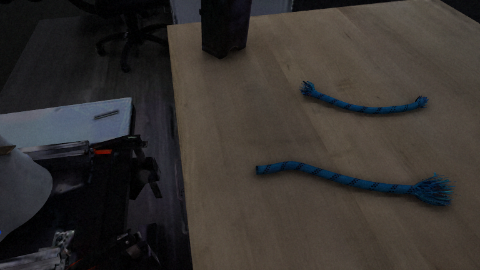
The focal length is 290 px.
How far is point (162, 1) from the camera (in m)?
1.913
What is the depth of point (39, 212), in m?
0.538
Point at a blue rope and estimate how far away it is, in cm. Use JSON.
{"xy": [423, 195], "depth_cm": 40.1}
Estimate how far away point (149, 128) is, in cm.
171.3
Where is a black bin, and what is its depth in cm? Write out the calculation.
Location: (227, 29)
Endpoints: (201, 29), (248, 29)
Apparent size = 248 - 201 = 47 px
Actual size ≈ 10.4 cm
Distance = focal length * actual size / apparent size = 290 * 10.4 / 47 = 64.2 cm
